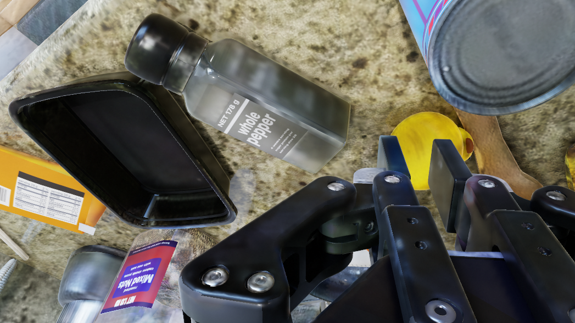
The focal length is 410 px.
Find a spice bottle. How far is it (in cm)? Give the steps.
Position in the image: (263, 106)
Opposite edges: (194, 68), (345, 144)
Size in the image = sqrt((345 - 194)^2 + (144 - 68)^2) = 169 px
True size ≈ 12.7 cm
Depth = focal length * true size / size in the image = 410 * 12.7 / 169 = 30.8 cm
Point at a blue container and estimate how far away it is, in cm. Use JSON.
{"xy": [488, 11], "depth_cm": 16.5}
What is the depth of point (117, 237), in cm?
60.8
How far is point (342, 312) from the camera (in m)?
0.081
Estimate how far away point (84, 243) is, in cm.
63.7
